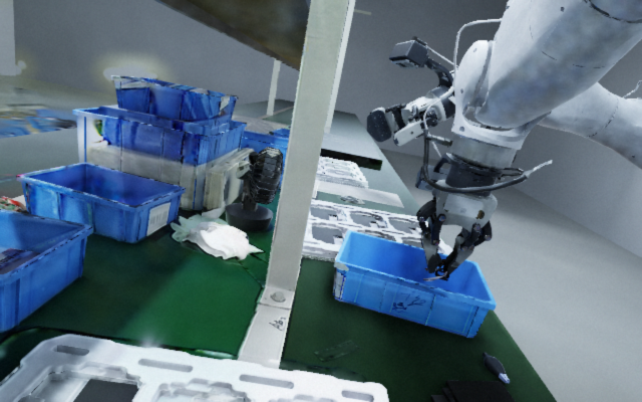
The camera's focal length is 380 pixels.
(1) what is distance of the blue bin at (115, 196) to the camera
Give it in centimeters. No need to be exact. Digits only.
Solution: 69
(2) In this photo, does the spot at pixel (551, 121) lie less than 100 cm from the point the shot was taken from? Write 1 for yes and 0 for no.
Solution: 1
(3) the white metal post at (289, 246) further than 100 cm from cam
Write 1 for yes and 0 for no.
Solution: 0
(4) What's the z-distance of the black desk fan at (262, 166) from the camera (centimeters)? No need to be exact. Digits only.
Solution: 66
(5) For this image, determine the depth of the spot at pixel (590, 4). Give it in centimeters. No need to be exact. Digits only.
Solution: 25
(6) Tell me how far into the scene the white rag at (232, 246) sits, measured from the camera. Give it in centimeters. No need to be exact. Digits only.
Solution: 59
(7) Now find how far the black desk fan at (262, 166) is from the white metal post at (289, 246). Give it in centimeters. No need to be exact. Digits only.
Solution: 21
